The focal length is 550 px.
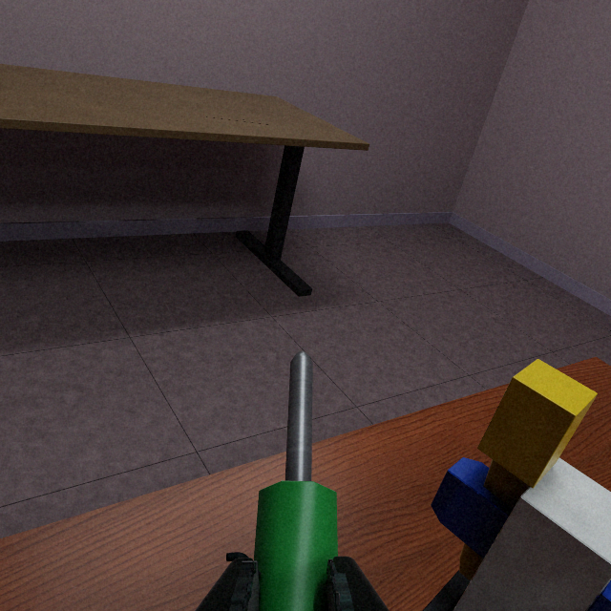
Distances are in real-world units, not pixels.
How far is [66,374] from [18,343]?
231 millimetres

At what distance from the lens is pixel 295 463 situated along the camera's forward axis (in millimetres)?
104

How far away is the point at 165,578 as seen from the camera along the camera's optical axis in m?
0.472

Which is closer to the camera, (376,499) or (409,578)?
(409,578)

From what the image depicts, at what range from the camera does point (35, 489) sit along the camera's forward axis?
4.500 ft

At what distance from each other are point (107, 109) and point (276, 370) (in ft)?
3.453

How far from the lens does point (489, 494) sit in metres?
0.149

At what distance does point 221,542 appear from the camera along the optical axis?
513mm

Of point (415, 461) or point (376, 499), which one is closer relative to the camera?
point (376, 499)

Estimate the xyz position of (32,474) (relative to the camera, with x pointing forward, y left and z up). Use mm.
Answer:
(1408, 693, -428)

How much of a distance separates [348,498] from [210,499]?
0.147m

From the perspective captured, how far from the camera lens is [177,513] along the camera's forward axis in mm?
530

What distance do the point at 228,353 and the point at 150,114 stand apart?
34.54 inches

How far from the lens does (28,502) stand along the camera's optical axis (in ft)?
4.381

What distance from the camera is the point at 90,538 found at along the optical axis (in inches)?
19.23

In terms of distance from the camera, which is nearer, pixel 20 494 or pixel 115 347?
pixel 20 494

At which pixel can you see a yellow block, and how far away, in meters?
[531,414], 0.131 meters

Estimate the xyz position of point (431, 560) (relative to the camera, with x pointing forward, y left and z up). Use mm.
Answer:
(546, -125, -252)
